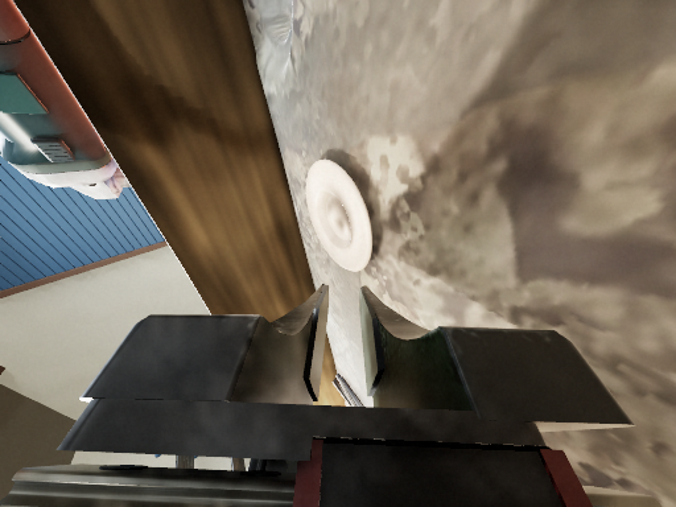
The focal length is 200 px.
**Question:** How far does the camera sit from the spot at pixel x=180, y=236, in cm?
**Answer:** 23.2

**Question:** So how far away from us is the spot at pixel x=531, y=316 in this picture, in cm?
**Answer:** 8.9

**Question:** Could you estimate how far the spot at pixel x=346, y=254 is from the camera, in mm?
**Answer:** 188

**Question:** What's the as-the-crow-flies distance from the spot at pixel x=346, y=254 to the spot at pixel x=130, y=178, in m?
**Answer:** 0.217

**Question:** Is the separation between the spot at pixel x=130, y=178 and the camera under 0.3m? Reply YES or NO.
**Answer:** YES

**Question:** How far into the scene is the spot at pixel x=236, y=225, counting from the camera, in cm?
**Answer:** 25.9

